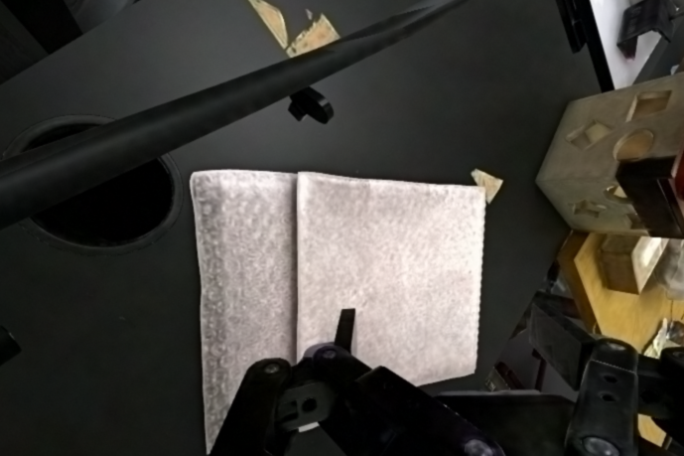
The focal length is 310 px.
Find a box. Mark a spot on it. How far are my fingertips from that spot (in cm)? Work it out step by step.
Where the fingertips would meet: at (438, 313), depth ≈ 16.6 cm
Box: at (624, 137), depth ≈ 36.2 cm
Forward = object depth - fingertip depth = 36.2 - 16.6 = 19.6 cm
Right of the fingertips ≈ 26.1 cm
Down from the fingertips ≈ -16.1 cm
Distance = √(forward² + right² + down²) = √(19.6² + 26.1² + (-16.1)²) = 36.4 cm
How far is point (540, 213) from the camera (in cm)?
43.9
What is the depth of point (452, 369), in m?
0.342
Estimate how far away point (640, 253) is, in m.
0.474
